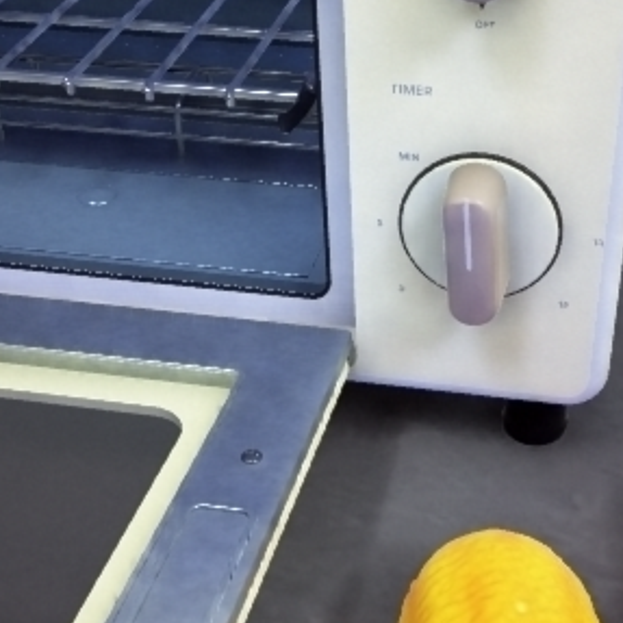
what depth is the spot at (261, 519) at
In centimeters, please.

24.7 centimeters

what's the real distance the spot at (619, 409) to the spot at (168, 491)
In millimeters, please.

144 millimeters

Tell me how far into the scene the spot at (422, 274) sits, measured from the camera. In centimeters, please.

29.0 centimeters

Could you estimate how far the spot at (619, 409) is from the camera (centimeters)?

34.4 centimeters

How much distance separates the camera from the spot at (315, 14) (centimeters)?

27.9 centimeters

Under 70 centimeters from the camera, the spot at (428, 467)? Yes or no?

yes

